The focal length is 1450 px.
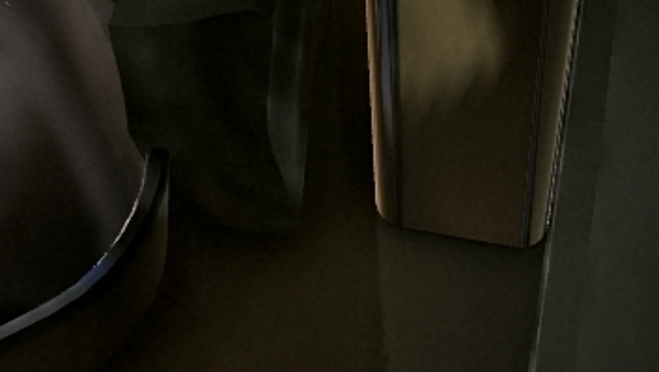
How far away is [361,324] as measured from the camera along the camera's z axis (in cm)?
30.4

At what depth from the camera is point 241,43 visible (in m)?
0.263

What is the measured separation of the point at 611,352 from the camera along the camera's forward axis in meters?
0.180

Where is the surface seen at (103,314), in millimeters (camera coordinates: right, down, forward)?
(-43, 25, 278)

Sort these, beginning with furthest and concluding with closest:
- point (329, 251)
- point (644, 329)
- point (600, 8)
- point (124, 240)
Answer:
point (329, 251), point (124, 240), point (600, 8), point (644, 329)

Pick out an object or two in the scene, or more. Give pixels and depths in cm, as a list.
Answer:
- bag (202, 60): 26.4 cm

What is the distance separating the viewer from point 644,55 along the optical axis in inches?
8.06

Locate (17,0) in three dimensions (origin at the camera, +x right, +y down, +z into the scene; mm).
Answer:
(-76, -45, 350)

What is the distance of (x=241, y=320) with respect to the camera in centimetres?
30.6

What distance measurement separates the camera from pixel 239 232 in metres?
0.318

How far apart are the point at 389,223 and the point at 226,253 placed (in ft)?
0.118

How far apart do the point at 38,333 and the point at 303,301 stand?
2.54 inches

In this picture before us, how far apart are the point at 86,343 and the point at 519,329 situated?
8.9 centimetres

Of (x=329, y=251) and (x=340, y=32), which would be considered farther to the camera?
(x=340, y=32)

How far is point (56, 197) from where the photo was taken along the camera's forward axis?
321 mm

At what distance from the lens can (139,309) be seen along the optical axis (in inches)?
11.62

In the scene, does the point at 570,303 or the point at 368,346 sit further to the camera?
the point at 368,346

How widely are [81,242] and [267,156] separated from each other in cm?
5.5
